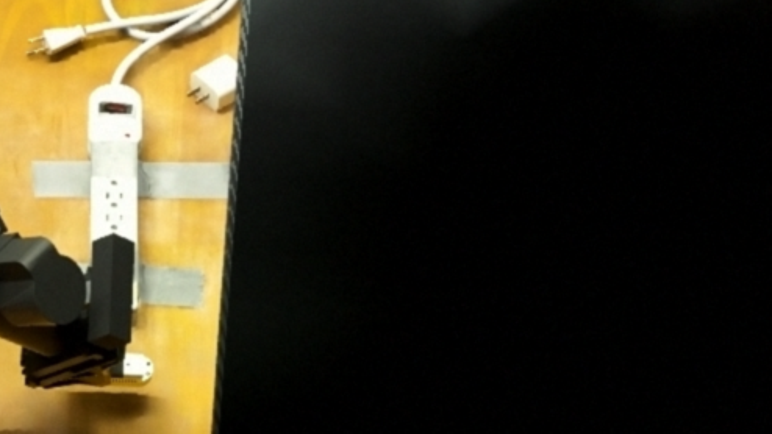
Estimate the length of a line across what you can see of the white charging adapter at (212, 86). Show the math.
Physical size ≈ 4.8 cm
Opposite edges: (209, 107), (216, 59)
Size in pixels = √((216 − 209)² + (107 − 59)²) = 49 px
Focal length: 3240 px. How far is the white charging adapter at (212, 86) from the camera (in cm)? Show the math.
Distance from the camera = focal length × physical size / size in pixels = 3240 × 4.8 / 49 = 317.4 cm
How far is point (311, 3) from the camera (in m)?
1.745
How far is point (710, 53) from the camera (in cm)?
178.1
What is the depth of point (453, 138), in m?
1.819
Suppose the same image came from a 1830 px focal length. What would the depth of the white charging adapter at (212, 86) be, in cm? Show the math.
Distance from the camera = focal length × physical size / size in pixels = 1830 × 4.8 / 49 = 179.3 cm
